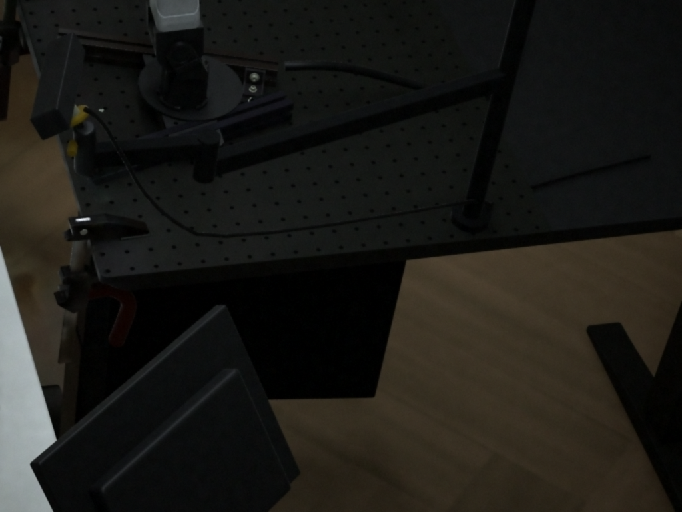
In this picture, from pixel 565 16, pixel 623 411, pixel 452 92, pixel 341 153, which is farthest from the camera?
pixel 623 411

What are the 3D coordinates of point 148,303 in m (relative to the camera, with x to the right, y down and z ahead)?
(-0.292, 0.071, 3.171)

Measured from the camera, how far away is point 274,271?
104.06 inches

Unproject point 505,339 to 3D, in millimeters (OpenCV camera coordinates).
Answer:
(303, 153, 3862)

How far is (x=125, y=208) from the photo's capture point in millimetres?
2644

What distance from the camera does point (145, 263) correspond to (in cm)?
257.9

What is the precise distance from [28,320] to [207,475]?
1.692 metres

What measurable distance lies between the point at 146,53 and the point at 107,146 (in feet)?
1.761

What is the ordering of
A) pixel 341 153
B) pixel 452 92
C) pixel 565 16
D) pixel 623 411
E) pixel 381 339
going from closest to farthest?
pixel 452 92, pixel 341 153, pixel 565 16, pixel 381 339, pixel 623 411

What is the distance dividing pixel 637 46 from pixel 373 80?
427 millimetres

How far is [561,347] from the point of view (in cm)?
386.8

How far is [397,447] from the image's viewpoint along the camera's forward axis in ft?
11.905

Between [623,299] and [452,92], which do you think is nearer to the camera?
[452,92]

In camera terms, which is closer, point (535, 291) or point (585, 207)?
point (585, 207)

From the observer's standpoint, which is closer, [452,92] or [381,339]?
[452,92]

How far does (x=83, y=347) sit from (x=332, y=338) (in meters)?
0.435

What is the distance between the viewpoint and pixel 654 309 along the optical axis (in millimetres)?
3979

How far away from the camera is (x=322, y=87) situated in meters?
2.875

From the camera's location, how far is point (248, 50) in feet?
9.543

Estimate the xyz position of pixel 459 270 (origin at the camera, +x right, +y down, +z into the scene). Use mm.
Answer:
(225, 27, 3981)

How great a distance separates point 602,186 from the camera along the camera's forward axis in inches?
111.33

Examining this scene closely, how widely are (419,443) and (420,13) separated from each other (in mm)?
914

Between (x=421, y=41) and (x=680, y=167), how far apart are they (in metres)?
0.410
